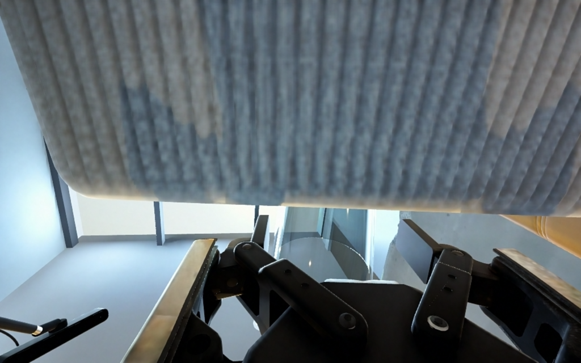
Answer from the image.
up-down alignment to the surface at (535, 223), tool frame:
6 cm down
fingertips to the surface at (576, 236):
29 cm
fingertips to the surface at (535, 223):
31 cm
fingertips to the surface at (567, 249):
31 cm
